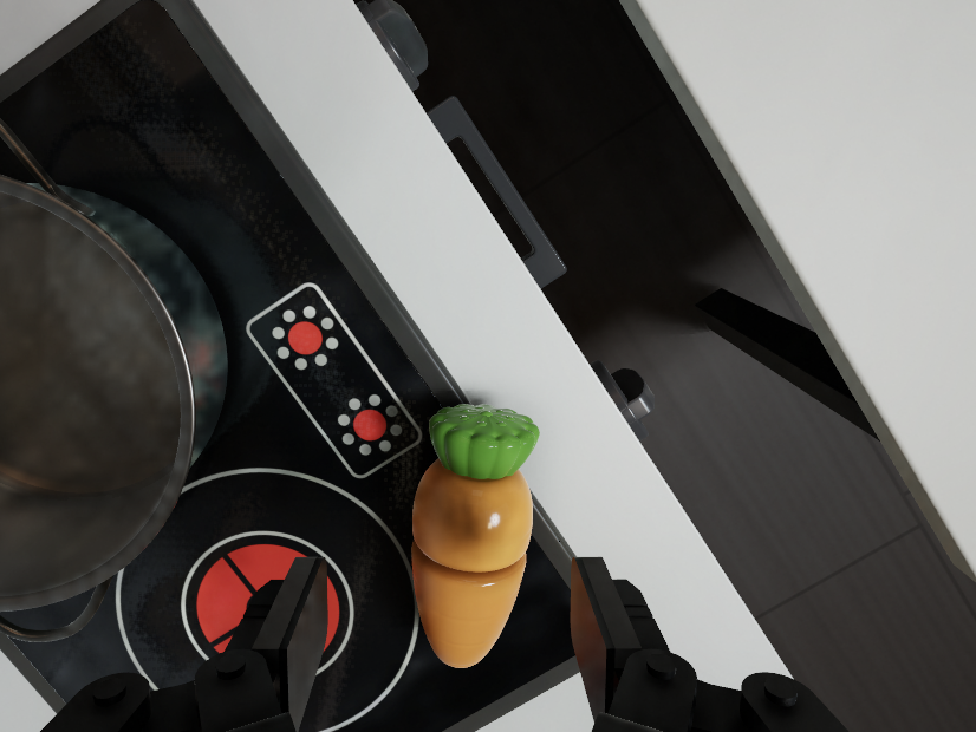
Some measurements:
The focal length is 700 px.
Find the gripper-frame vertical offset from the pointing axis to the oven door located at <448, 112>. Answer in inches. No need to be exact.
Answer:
6 inches up
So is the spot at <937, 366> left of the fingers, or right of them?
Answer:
right
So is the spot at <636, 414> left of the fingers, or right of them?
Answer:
right
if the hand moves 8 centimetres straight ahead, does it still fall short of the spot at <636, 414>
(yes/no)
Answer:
yes
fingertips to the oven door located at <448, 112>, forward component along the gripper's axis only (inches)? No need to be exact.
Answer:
9 inches
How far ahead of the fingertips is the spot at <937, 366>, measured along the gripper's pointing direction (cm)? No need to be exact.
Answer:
19 centimetres
